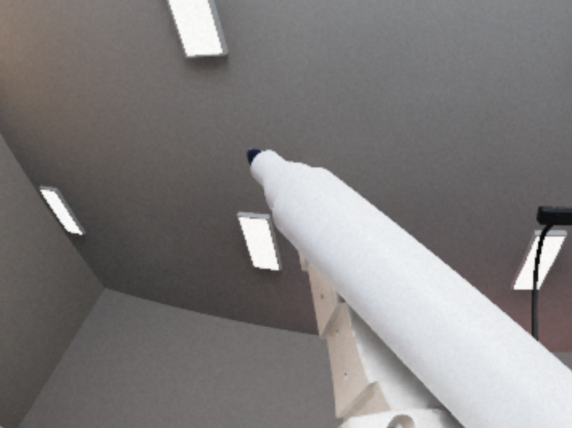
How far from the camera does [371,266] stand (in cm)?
7.6

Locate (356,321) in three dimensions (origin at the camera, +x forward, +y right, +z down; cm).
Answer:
(8.8, 1.5, 2.2)

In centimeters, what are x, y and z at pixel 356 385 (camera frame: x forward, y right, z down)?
(8.2, 1.5, 3.4)

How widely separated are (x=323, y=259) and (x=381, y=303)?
0.052ft

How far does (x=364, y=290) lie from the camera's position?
0.076m

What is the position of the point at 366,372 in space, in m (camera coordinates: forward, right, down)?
(0.079, 0.016, 0.030)

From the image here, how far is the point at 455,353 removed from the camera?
2.45 inches

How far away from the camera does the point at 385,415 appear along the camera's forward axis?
0.205ft

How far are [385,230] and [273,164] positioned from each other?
36 millimetres

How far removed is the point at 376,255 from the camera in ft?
0.250

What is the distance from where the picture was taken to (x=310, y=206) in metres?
0.088

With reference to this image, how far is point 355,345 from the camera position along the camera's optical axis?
8.5 cm

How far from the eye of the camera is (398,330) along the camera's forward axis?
0.070 meters

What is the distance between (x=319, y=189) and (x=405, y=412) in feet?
0.155

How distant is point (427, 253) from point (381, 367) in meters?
0.023

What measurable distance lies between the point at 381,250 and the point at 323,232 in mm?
13

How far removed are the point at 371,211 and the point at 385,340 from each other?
25 millimetres

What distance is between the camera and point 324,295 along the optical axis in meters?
0.100
